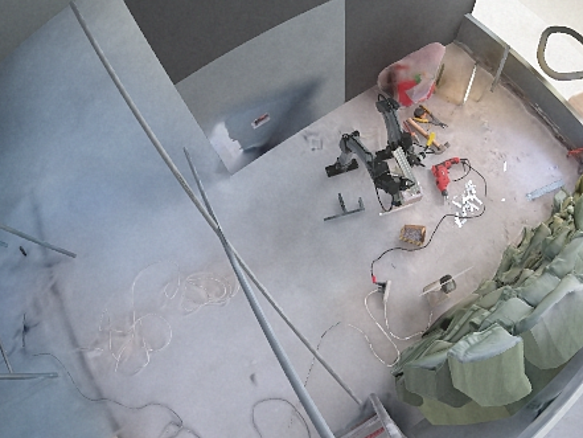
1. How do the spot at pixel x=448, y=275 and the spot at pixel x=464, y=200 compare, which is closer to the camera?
the spot at pixel x=448, y=275
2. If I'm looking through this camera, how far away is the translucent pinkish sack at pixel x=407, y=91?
approx. 2.01 m
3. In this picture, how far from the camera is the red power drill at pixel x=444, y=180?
approx. 1.89 m
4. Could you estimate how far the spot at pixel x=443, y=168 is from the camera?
approx. 1.93 m
